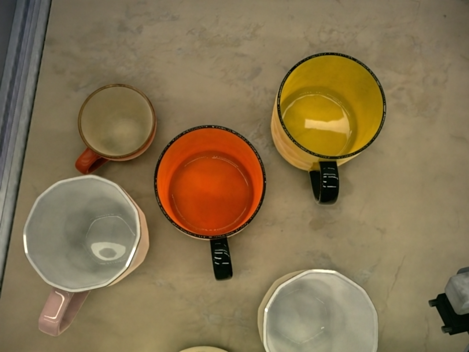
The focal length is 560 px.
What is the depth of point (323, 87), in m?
0.53
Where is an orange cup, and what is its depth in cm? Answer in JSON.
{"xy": [204, 195], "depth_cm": 51.7}
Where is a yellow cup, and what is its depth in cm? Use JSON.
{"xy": [339, 102], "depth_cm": 53.5}
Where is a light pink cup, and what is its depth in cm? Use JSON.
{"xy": [81, 253], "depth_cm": 50.2}
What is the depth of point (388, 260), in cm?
52.2
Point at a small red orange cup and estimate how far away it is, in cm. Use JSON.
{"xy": [116, 107], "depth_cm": 51.6}
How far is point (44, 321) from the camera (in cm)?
40.5
